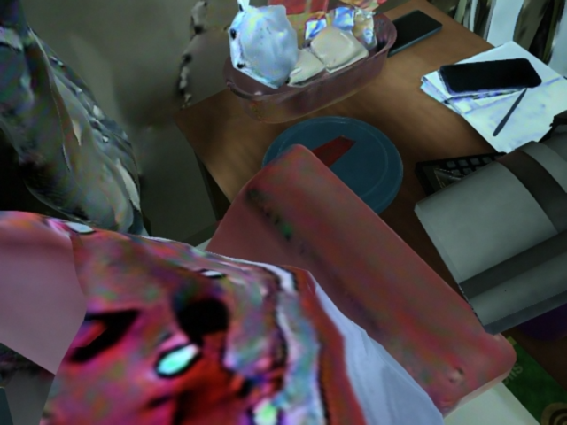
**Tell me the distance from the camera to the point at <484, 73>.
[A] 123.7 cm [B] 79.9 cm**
[B]

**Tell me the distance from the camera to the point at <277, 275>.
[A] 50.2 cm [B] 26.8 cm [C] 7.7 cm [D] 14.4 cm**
[D]

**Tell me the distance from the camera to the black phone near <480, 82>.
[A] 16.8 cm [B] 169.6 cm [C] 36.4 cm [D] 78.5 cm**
[D]

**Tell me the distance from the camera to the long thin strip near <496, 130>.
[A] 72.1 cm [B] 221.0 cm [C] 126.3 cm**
[A]

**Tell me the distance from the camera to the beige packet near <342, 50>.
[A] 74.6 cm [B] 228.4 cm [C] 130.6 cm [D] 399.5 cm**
[A]

